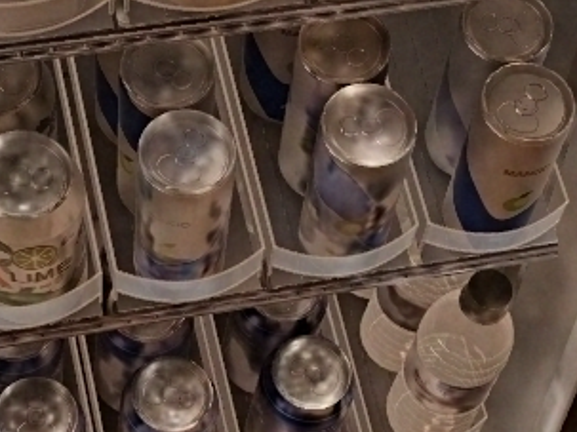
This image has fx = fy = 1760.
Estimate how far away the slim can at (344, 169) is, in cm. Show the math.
True span ~ 5.2 cm
Endpoints: (310, 163), (403, 181)
Apparent span = sqrt((403 - 310)**2 + (181 - 163)**2) = 95 px
Distance from the camera = focal length * true span / apparent span = 1760 * 5.2 / 95 = 96.3 cm
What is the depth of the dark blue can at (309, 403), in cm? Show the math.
True span ~ 6.4 cm
Endpoints: (255, 388), (346, 414)
Apparent span = sqrt((346 - 255)**2 + (414 - 388)**2) = 95 px
Distance from the camera = focal length * true span / apparent span = 1760 * 6.4 / 95 = 118.6 cm
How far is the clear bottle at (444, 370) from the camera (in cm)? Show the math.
True span ~ 6.4 cm
Endpoints: (407, 351), (489, 394)
Apparent span = sqrt((489 - 407)**2 + (394 - 351)**2) = 93 px
Distance from the camera = focal length * true span / apparent span = 1760 * 6.4 / 93 = 121.1 cm
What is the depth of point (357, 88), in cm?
96.0
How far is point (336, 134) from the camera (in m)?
0.948
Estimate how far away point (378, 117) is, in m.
0.955
